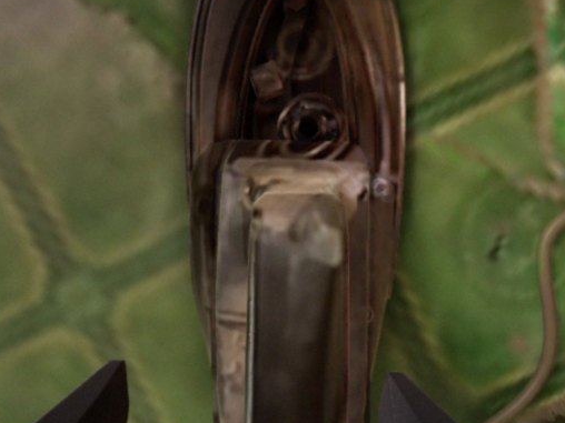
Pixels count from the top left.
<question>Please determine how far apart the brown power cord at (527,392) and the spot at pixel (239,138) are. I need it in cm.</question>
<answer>19.1 centimetres</answer>
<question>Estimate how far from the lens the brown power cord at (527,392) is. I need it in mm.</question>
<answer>272 millimetres</answer>
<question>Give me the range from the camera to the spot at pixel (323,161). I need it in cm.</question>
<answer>20.9 centimetres</answer>
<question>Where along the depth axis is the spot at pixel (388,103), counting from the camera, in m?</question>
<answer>0.248 metres</answer>
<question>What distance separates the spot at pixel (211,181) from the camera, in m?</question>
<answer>0.230 metres</answer>
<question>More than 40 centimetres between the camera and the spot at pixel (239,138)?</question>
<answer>Nope</answer>
